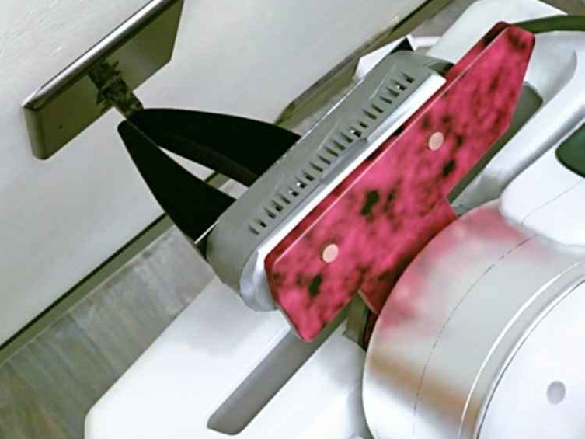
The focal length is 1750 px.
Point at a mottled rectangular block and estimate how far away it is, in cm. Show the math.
Position in the image: (114, 90)
Endpoints: (110, 84), (134, 113)
Apparent span = sqrt((134 - 110)^2 + (113 - 84)^2) = 38 px
Real span: about 1.4 cm
Depth = focal length * real span / apparent span = 1750 * 1.4 / 38 = 64.5 cm
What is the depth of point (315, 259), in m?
0.469
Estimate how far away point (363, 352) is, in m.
0.499
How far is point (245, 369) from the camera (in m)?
0.517
